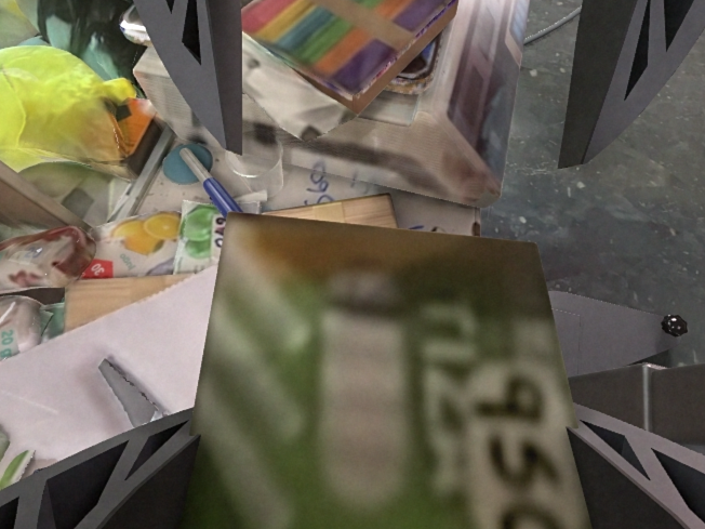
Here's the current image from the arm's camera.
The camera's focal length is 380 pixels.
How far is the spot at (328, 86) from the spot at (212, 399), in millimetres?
about 204mm
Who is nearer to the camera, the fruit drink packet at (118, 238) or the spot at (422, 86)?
the spot at (422, 86)
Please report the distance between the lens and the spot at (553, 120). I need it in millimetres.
about 1514mm
